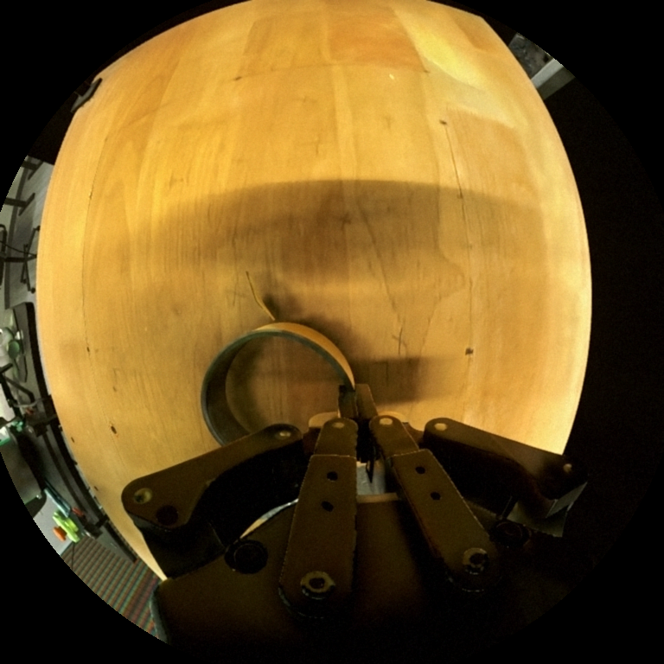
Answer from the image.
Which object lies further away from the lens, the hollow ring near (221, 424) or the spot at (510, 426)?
the spot at (510, 426)
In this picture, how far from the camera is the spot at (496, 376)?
approximately 13.7 cm
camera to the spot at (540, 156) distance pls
approximately 11.0 cm
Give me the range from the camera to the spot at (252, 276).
approximately 13.0 cm
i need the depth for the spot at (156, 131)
approximately 11.2 cm
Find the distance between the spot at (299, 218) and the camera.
approximately 12.5 cm
